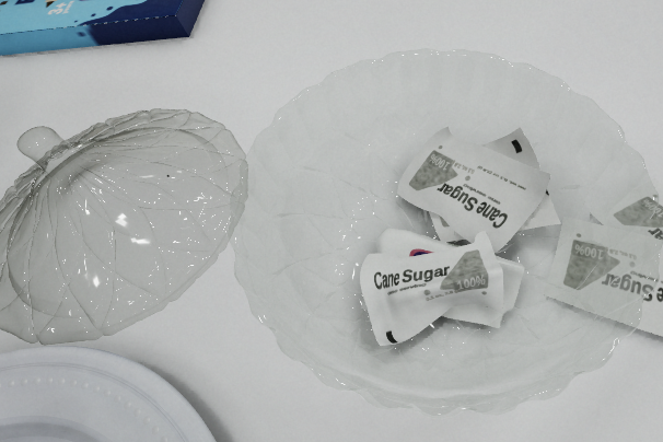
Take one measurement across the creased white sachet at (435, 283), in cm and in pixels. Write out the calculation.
Physical size ≈ 4.9 cm
Edges: (365, 303), (500, 265)
Size in the image = √((500 - 365)² + (303 - 265)²) = 140 px
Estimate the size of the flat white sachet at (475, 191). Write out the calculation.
Physical size ≈ 5.4 cm
Edges: (411, 162), (529, 216)
Size in the image = √((529 - 411)² + (216 - 162)²) = 130 px
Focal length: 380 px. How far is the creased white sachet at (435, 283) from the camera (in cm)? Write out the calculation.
Distance from the camera = focal length × physical size / size in the image = 380 × 4.9 / 140 = 13.3 cm
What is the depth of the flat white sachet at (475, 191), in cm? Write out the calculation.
Distance from the camera = focal length × physical size / size in the image = 380 × 5.4 / 130 = 15.8 cm
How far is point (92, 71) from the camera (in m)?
0.257
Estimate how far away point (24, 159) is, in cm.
21.7
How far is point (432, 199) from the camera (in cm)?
16.3
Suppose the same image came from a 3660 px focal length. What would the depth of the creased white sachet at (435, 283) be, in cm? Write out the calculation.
Distance from the camera = focal length × physical size / size in the image = 3660 × 4.9 / 140 = 128.1 cm
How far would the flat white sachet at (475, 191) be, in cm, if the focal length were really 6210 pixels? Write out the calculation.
Distance from the camera = focal length × physical size / size in the image = 6210 × 5.4 / 130 = 258.0 cm
